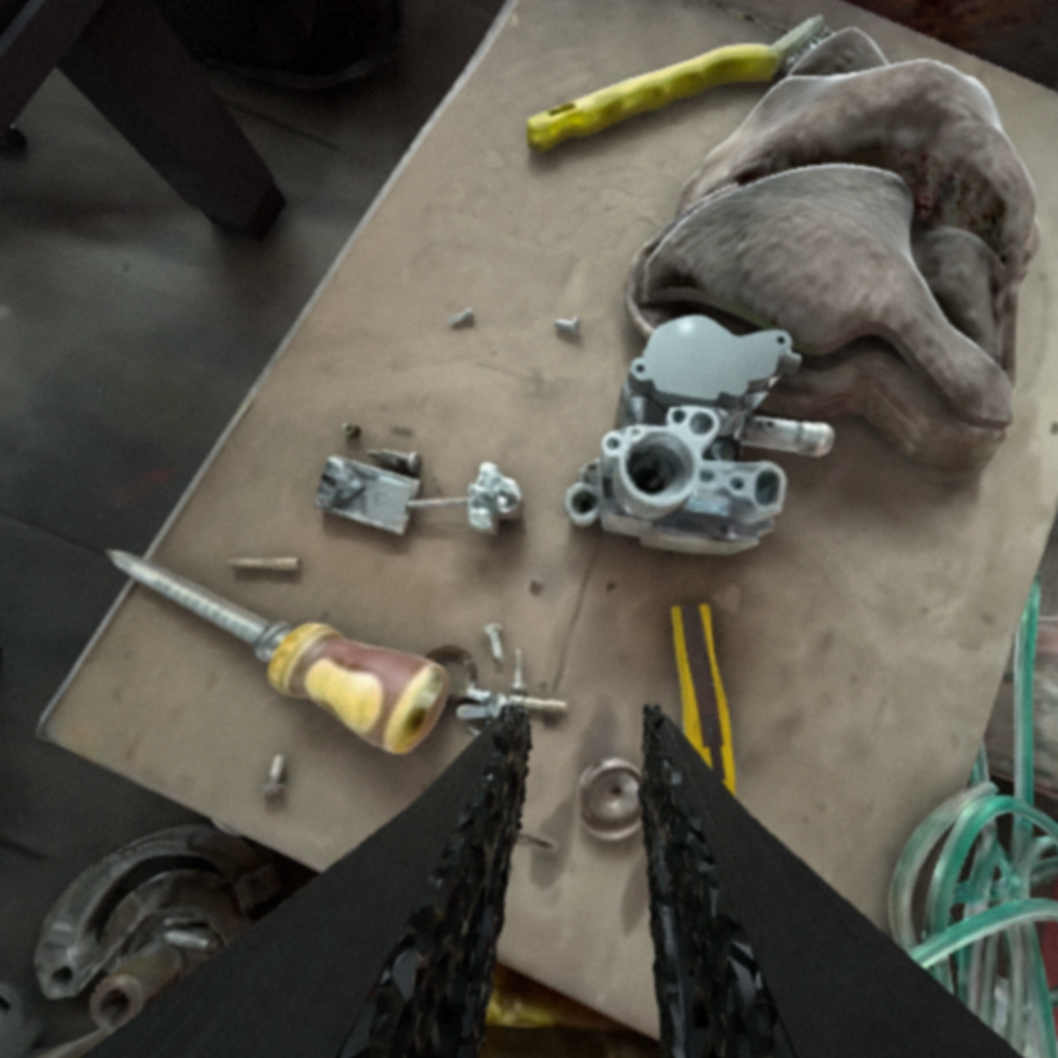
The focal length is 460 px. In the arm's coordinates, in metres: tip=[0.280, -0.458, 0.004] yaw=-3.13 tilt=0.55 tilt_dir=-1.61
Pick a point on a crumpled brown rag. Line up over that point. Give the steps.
Crumpled brown rag: at (870, 240)
Where the gripper would land: (581, 672)
Error right in the image: about 0.091 m
Error up in the image: about 0.149 m
Image right, in the arm's axes = (cos(yaw), sin(yaw)) = (cos(-3.13), sin(-3.13)) = (-1.000, -0.012)
Image up, in the arm's axes = (-sin(yaw), cos(yaw)) = (0.012, -1.000)
Move = error right * image right + error up * image up = 0.091 * (-1.000, -0.012) + 0.149 * (0.012, -1.000) = (-0.089, -0.150) m
Goal = tip + move = (0.280, -0.458) + (-0.089, -0.150) = (0.191, -0.608) m
Length of the move = sqrt((-0.089)^2 + (-0.150)^2) = 0.174 m
Already lined up (within 0.02 m)? 0.174 >= 0.02, so no
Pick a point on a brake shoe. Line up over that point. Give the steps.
Brake shoe: at (73, 954)
Where the gripper would land: (581, 672)
Error right in the image: about -0.258 m
Error up in the image: about -0.160 m
Image right, in the arm's axes = (cos(yaw), sin(yaw)) = (cos(-3.13), sin(-3.13)) = (-1.000, -0.012)
Image up, in the arm's axes = (-sin(yaw), cos(yaw)) = (0.012, -1.000)
Move = error right * image right + error up * image up = -0.258 * (-1.000, -0.012) + (-0.160) * (0.012, -1.000) = (0.256, 0.163) m
Goal = tip + move = (0.280, -0.458) + (0.256, 0.163) = (0.536, -0.295) m
Length of the move = sqrt(0.256^2 + 0.163^2) = 0.303 m
Already lined up (within 0.02 m)? 0.303 >= 0.02, so no
